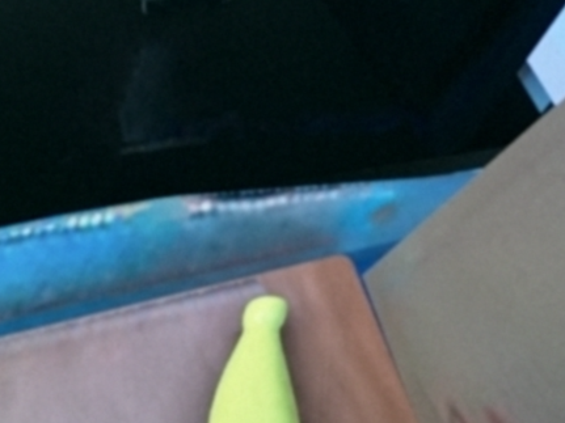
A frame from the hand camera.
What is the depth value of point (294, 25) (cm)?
Estimated at 35.1 centimetres.
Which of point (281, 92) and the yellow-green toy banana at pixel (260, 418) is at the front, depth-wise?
The yellow-green toy banana at pixel (260, 418) is nearer the lens.
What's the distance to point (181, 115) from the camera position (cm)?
Close to 30.3 centimetres.
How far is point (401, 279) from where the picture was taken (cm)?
I'd estimate 20.8 centimetres.
